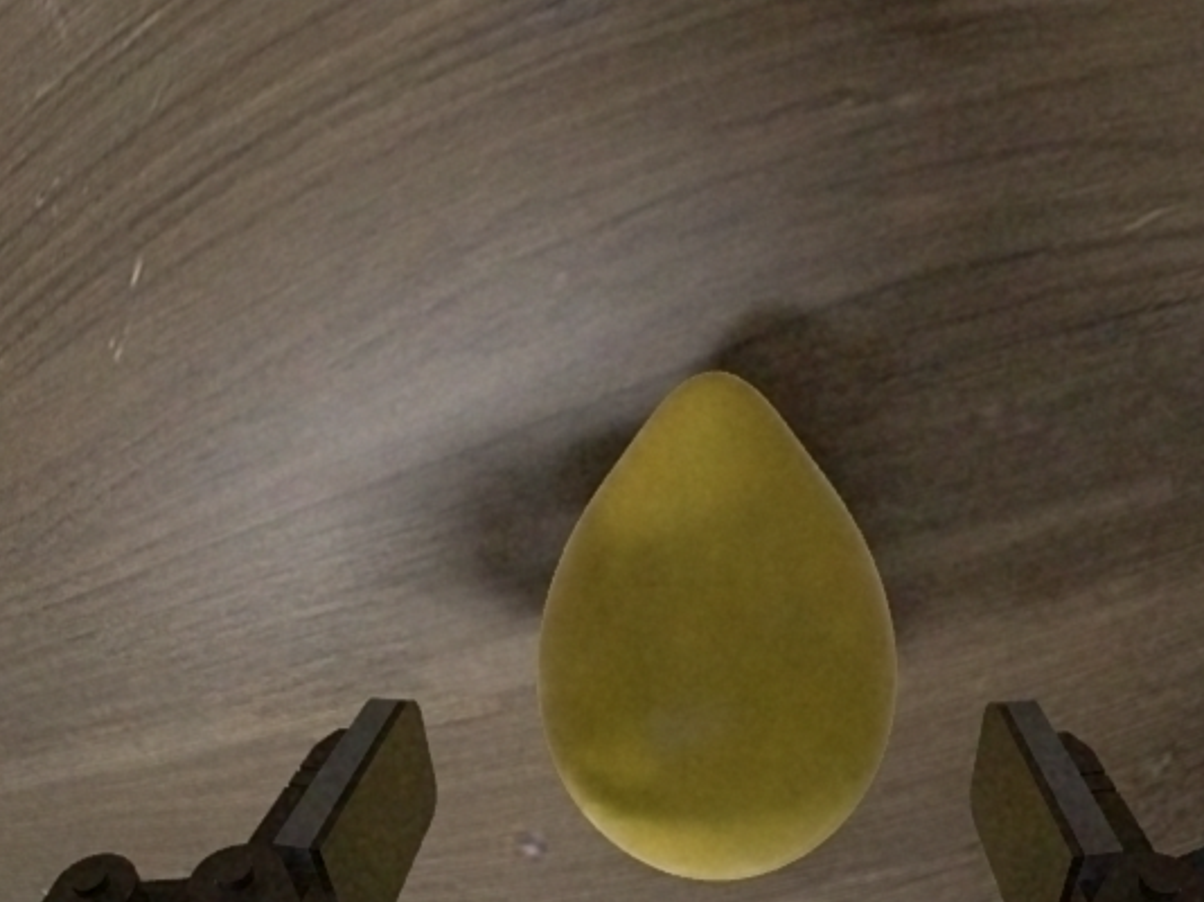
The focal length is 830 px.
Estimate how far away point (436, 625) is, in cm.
16.8
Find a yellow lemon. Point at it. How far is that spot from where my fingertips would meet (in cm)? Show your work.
Where the fingertips would meet: pixel (701, 735), depth ≈ 12.7 cm
Yellow lemon: pixel (700, 709), depth ≈ 10.7 cm
Ahead = object depth - fingertip depth = 10.7 - 12.7 = -2.0 cm
Right of the fingertips ≈ 0.0 cm
Down from the fingertips ≈ -0.9 cm
Distance = √(ahead² + right² + down²) = √((-2.0)² + 0.0² + (-0.9)²) = 2.2 cm
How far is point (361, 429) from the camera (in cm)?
15.3
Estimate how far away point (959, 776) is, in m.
0.182
